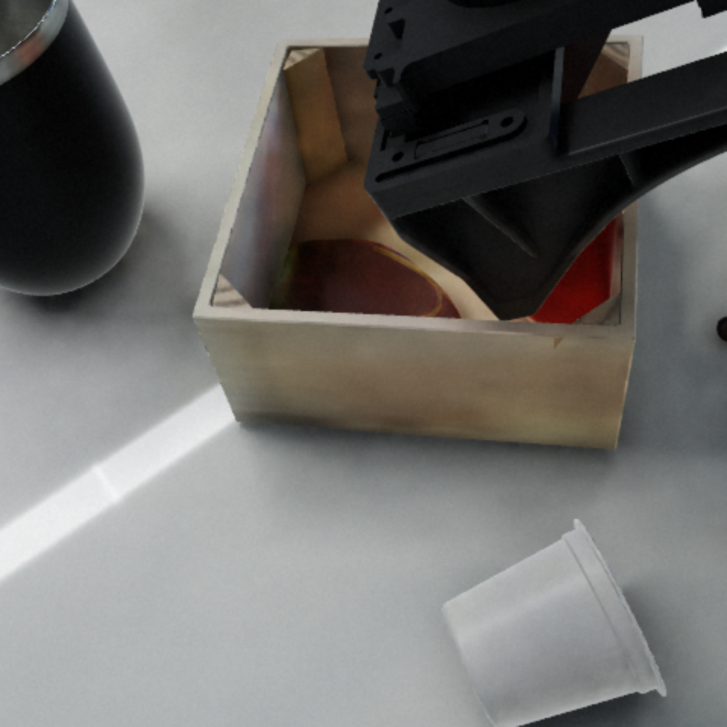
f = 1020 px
What depth would a depth sensor at the camera report for the spot at (x=357, y=695)? Use a full sentence. -> In this image, the depth of the spot at (x=357, y=695) is roughly 301 millimetres.
Estimate the camera's range to the spot at (x=103, y=201). Use a full sentence. -> The camera is separated from the spot at (x=103, y=201) by 367 millimetres.
Which is at less depth: the spot at (x=386, y=648) or the spot at (x=562, y=642)? Use a full sentence. -> In the comparison between the spot at (x=386, y=648) and the spot at (x=562, y=642), the closer to the camera is the spot at (x=562, y=642).
What's the depth to the spot at (x=708, y=196)? Use a full sentence. -> Measured from the camera, the spot at (x=708, y=196) is 395 millimetres away.
Can you tell me which is farther away, the spot at (x=692, y=110) or the spot at (x=90, y=588)? Use a full sentence. -> Of the pair the spot at (x=692, y=110) and the spot at (x=90, y=588), the one farther out is the spot at (x=90, y=588).
